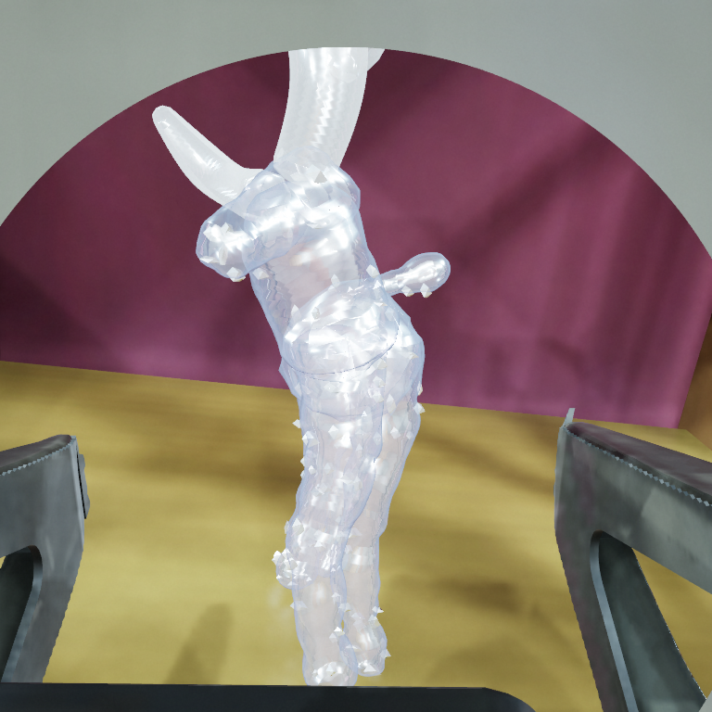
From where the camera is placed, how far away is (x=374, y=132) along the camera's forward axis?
1.112 feet

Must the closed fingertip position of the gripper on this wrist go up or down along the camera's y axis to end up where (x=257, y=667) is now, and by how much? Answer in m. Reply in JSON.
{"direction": "down", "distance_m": 0.049}

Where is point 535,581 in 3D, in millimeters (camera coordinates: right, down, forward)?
(48, 60, 220)

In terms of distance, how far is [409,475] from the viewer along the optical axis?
273 millimetres

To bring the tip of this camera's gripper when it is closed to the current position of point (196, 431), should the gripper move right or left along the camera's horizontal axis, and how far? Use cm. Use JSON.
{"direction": "left", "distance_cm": 5.0}

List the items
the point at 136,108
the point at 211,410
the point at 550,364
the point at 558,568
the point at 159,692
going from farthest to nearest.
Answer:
the point at 550,364 → the point at 136,108 → the point at 211,410 → the point at 558,568 → the point at 159,692

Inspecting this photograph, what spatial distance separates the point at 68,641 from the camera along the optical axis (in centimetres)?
17.1

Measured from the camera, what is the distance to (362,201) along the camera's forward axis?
34.9 cm

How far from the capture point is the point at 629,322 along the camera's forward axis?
375 mm

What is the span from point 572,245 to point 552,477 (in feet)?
0.398

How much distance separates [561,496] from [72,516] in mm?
66

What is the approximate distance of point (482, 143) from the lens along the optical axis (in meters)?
0.346

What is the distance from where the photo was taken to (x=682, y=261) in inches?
14.35

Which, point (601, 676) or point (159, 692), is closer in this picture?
point (159, 692)

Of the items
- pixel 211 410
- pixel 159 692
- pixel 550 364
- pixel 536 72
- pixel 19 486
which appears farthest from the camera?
pixel 550 364

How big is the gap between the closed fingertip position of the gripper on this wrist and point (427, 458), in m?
0.173

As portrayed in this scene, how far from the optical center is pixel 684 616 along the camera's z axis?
21.4 cm

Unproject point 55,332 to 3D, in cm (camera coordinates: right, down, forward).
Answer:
(-12.9, -1.0, 35.4)

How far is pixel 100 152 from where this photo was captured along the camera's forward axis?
1.080 feet

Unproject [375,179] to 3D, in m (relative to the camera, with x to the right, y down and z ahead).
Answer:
(0.008, -0.074, 0.346)

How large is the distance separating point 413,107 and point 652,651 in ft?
0.909

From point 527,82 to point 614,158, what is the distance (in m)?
0.359

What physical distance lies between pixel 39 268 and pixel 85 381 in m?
0.064

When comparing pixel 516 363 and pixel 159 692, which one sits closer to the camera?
pixel 159 692

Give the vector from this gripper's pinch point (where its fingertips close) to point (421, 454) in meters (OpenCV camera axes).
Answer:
(0.028, 0.019, 0.172)

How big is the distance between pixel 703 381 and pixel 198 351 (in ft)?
0.706

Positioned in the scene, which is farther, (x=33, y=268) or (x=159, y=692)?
(x=33, y=268)
